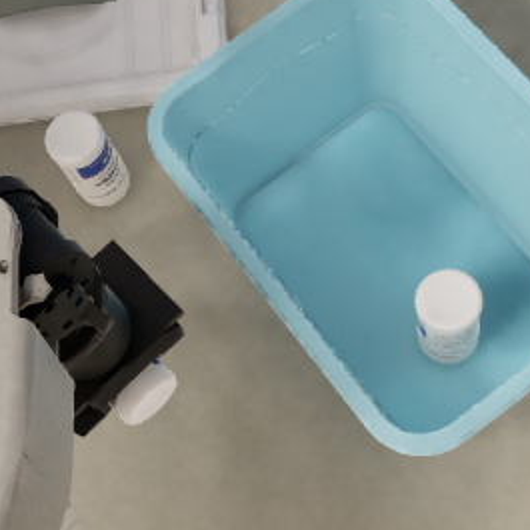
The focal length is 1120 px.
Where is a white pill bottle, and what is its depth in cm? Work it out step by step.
Location: (87, 165)
Edges: (64, 171), (107, 138)
Size in pixels = sqrt((107 - 64)^2 + (171 - 138)^2) = 54 px
Actual size: about 4.2 cm
Depth = focal length * actual size / size in pixels = 1120 * 4.2 / 54 = 87.1 cm
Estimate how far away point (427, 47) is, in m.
0.79
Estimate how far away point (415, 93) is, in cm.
85.1
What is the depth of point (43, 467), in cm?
49.6
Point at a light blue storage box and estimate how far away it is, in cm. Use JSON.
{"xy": [321, 209], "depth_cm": 88.2}
